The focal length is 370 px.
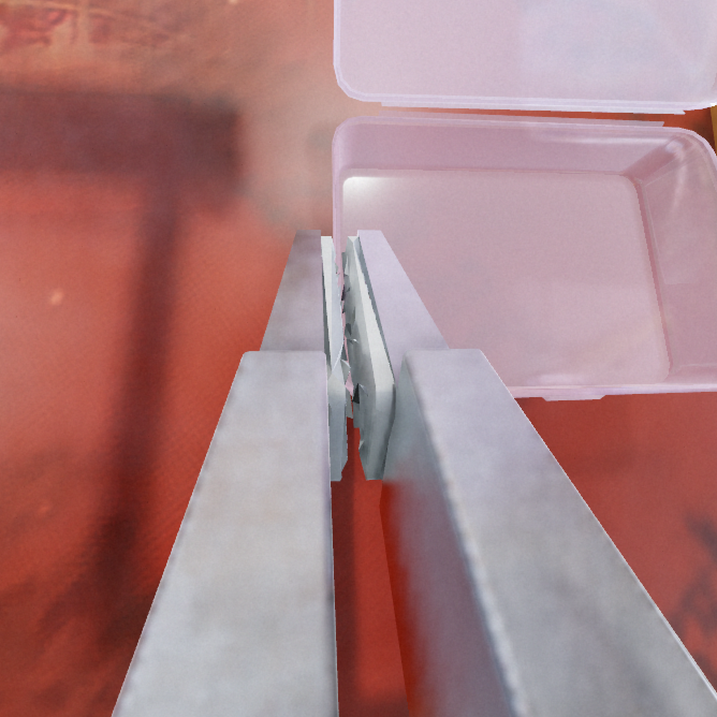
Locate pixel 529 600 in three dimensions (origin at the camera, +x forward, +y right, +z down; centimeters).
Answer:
(2.1, 0.8, 1.1)

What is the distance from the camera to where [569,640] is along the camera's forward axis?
20 mm

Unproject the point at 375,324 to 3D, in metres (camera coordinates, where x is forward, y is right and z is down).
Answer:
(0.045, 0.001, -0.005)

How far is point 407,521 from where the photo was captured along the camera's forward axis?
3.6 cm

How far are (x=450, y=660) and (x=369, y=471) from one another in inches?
0.81

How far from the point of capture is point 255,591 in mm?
20

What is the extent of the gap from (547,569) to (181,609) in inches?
0.70

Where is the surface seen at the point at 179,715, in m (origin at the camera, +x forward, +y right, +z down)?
(0.017, -0.007, 0.013)

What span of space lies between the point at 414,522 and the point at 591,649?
0.014 metres

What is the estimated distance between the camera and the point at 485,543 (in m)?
0.023

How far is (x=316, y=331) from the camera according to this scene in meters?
0.043

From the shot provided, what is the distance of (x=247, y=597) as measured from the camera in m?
0.020

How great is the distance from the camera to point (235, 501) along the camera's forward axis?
23mm

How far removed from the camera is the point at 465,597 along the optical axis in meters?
0.023

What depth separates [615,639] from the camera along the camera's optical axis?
2.0 cm
